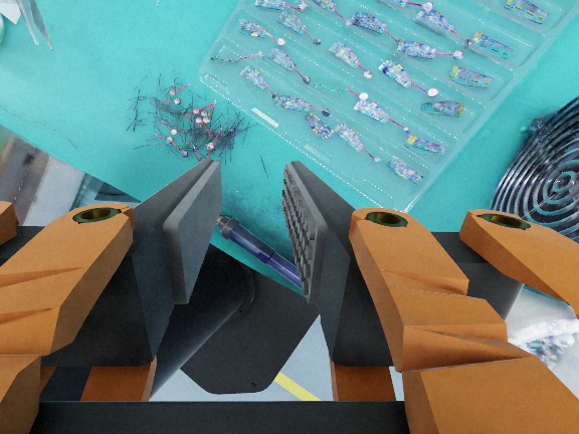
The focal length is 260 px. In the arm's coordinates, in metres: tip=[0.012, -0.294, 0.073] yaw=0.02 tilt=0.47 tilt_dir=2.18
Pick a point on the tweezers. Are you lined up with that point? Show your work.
Tweezers: pixel (34, 13)
Going straight down, the gripper lands at: (292, 200)
Offset right in the picture: about -0.180 m
Offset up in the picture: about 0.134 m
Picture right, in the arm's axes = (cos(yaw), sin(yaw)) = (cos(0.02), sin(0.02)) = (1.000, 0.020)
Picture up, in the arm's axes = (-sin(yaw), cos(yaw)) = (-0.020, 1.000)
Move = offset right * picture right + offset up * picture up = -0.180 * (1.000, 0.020) + 0.134 * (-0.020, 1.000) = (-0.183, 0.130) m
Goal = tip + move = (0.012, -0.294) + (-0.183, 0.130) = (-0.171, -0.164) m
Distance to move = sqrt((-0.183)^2 + 0.130^2) = 0.224 m
Lined up (within 0.02 m)? 0.224 >= 0.02, so no
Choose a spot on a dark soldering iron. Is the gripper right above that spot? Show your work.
Dark soldering iron: pixel (269, 257)
Going straight down, the gripper lands at: (292, 200)
Offset right in the picture: about -0.016 m
Offset up in the picture: about -0.051 m
Picture right, in the arm's axes = (cos(yaw), sin(yaw)) = (cos(0.02), sin(0.02)) = (1.000, 0.020)
Picture up, in the arm's axes = (-sin(yaw), cos(yaw)) = (-0.020, 1.000)
Move = offset right * picture right + offset up * picture up = -0.016 * (1.000, 0.020) + (-0.051) * (-0.020, 1.000) = (-0.015, -0.051) m
Goal = tip + move = (0.012, -0.294) + (-0.015, -0.051) = (-0.003, -0.345) m
Distance to move = sqrt((-0.015)^2 + (-0.051)^2) = 0.053 m
Lined up (within 0.02 m)? 0.053 >= 0.02, so no
